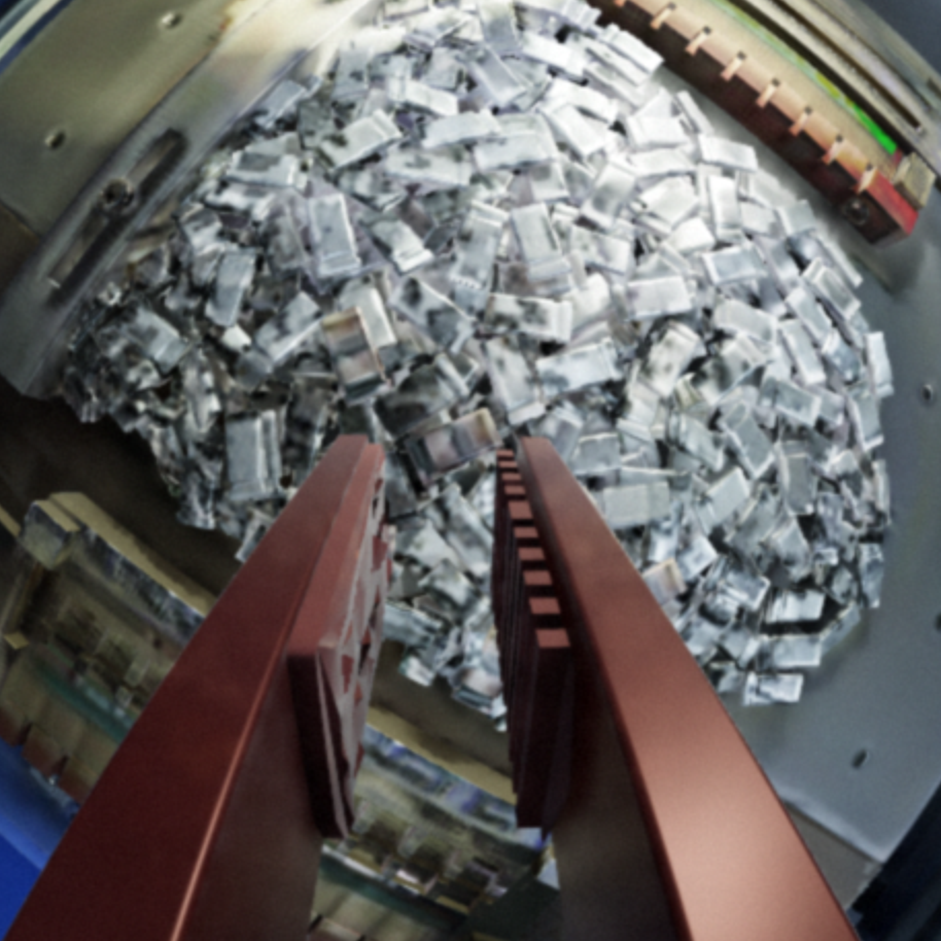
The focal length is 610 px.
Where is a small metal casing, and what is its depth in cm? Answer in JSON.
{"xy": [353, 375], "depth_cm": 10.7}
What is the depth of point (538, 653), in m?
0.04
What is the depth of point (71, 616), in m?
0.12
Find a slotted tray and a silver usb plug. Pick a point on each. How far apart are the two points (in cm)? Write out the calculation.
Slotted tray: at (81, 589), depth ≈ 11.3 cm
Silver usb plug: at (538, 326), depth ≈ 11.4 cm
Gap in the image plane ≈ 11.1 cm
Depth gap = 11.4 - 11.3 = 0.1 cm
Total distance = √(gap in the image plane² + depth gap²) = √(11.1² + 0.1²) = 11.1 cm
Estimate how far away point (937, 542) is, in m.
0.14
